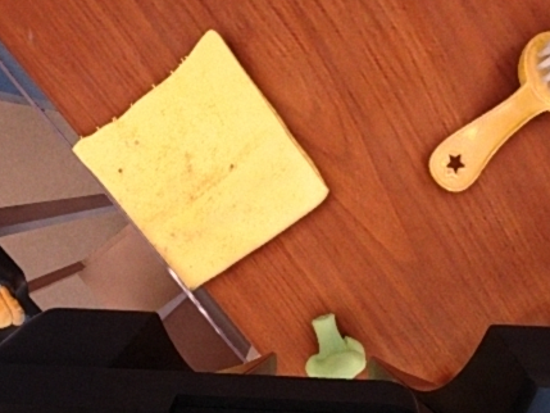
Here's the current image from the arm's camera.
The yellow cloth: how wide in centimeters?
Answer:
10.3 cm
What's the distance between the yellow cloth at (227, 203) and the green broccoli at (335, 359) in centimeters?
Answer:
10.5 cm
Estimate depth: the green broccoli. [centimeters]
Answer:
16.8 cm
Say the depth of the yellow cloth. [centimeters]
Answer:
17.2 cm
